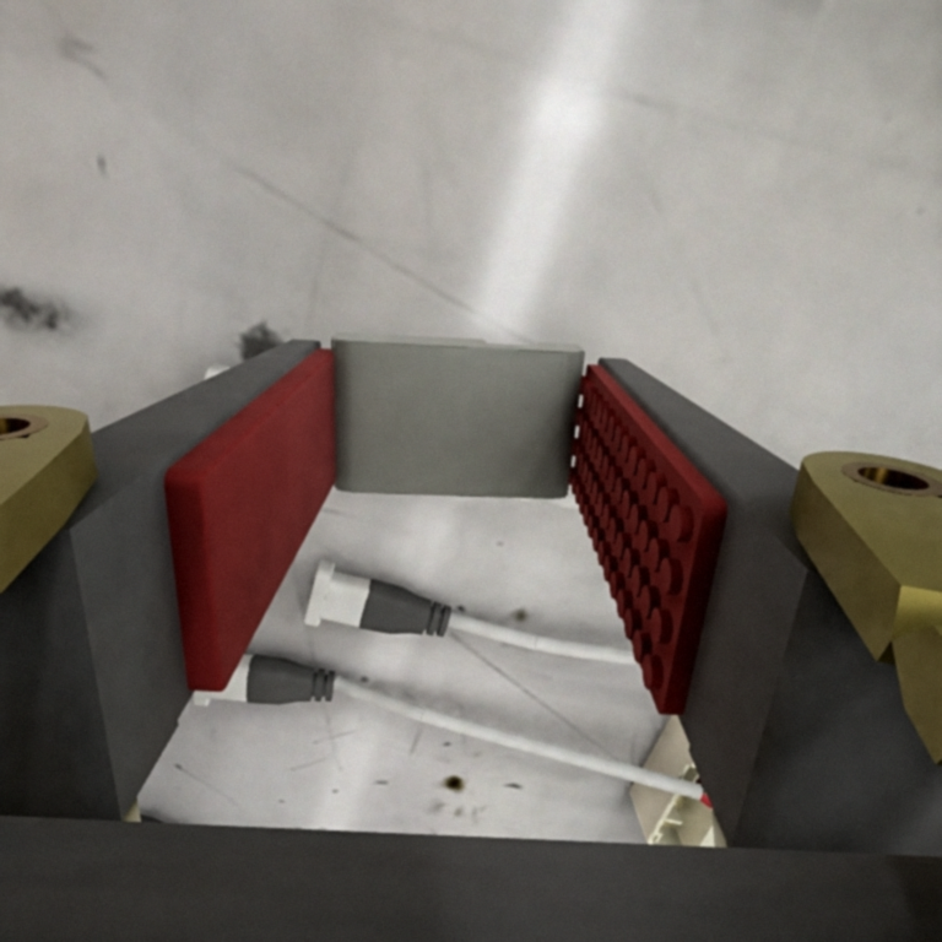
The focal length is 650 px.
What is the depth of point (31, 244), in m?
0.147
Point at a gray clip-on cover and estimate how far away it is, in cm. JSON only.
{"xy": [415, 396], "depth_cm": 10.1}
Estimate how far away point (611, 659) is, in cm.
17.9
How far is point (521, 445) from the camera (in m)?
0.104
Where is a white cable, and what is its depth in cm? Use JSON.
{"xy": [362, 606], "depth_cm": 17.6}
